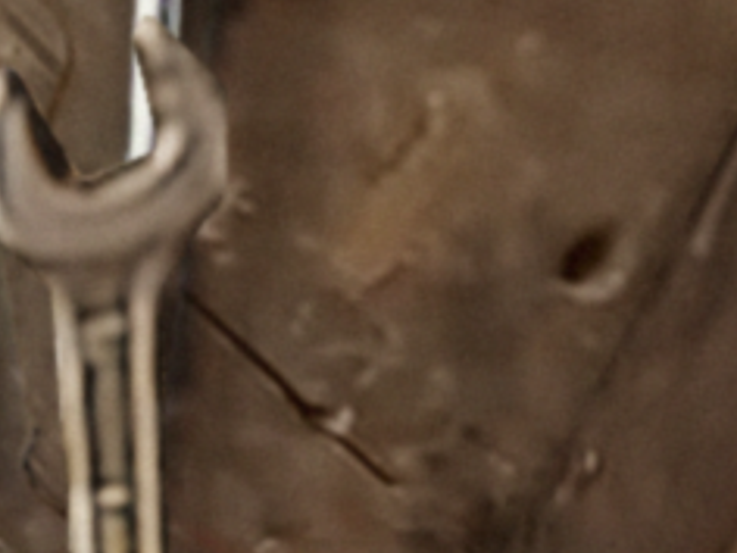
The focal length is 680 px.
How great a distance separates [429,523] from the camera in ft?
0.486

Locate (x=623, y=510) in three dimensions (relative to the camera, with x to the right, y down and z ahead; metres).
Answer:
(0.037, 0.039, 0.126)

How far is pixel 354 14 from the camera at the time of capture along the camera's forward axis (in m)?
0.124

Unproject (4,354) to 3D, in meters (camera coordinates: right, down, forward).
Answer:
(-0.076, 0.016, 0.128)

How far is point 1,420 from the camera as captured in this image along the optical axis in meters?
0.132

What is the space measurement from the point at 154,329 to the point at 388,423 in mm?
87

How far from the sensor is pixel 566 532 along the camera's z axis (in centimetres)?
13.6

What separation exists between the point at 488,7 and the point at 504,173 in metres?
0.026

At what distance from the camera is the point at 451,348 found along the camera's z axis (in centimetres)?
13.9

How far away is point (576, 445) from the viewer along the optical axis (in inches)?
5.60

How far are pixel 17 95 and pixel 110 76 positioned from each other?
7.3 cm

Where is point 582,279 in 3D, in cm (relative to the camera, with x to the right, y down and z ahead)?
(3.2, 0.2, 13.9)

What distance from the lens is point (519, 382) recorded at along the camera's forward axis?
5.61 inches

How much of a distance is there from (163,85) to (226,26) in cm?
7.0

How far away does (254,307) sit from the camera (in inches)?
5.24

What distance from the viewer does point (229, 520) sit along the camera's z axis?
0.143 metres
